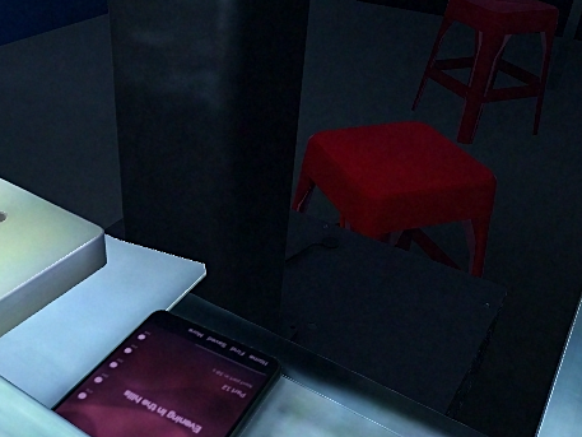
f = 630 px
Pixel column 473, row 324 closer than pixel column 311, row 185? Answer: Yes
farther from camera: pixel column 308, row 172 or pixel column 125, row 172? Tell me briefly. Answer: Pixel column 308, row 172 is further away.
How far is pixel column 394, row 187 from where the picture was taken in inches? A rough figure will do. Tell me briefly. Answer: 44 inches from the camera.
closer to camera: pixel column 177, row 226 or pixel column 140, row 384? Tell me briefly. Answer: Pretty sure it's pixel column 140, row 384.
